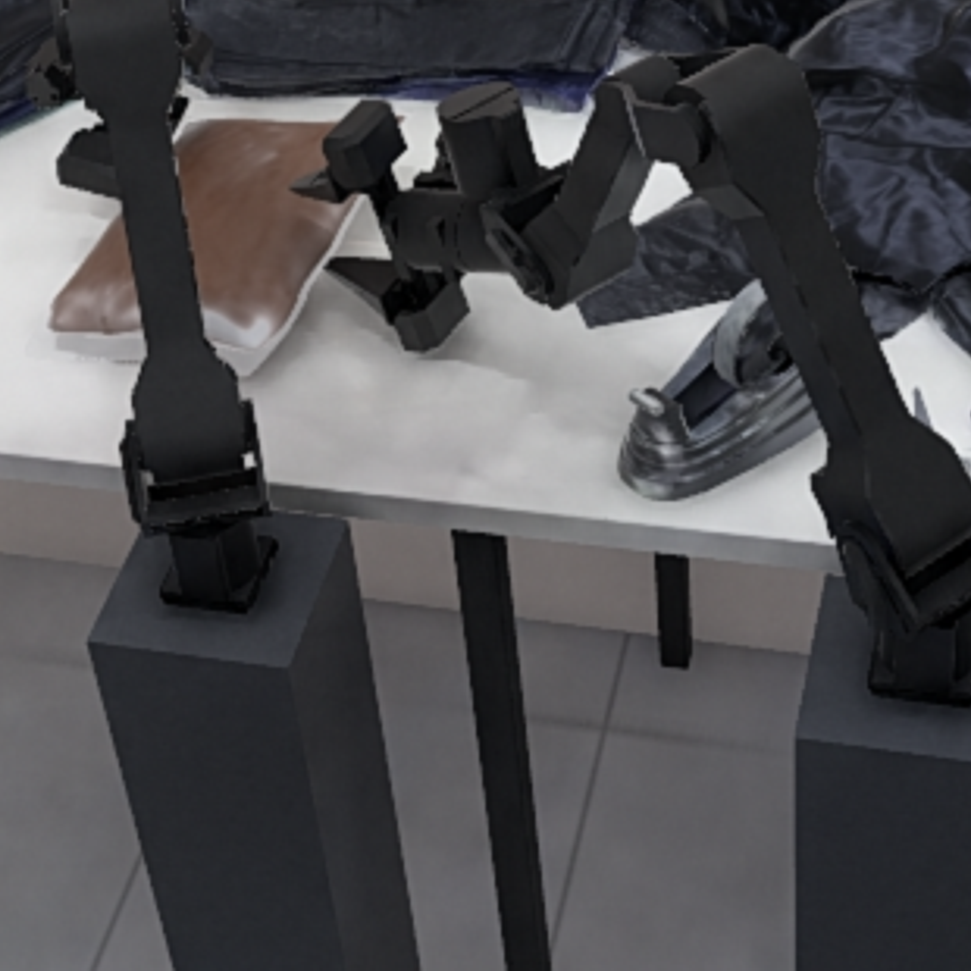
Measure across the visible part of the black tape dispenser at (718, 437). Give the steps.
Physical size ≈ 8.4 cm
Edges: (678, 369), (741, 475)
Size in pixels = √((741 − 678)² + (475 − 369)²) = 123 px
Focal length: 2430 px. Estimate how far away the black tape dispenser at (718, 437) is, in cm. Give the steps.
Depth = focal length × physical size / size in pixels = 2430 × 8.4 / 123 = 166.0 cm
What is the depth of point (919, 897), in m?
1.512
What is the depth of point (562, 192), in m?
1.551
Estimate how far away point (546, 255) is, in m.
1.582
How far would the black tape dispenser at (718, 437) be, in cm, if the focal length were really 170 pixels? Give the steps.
Depth = focal length × physical size / size in pixels = 170 × 8.4 / 123 = 11.6 cm
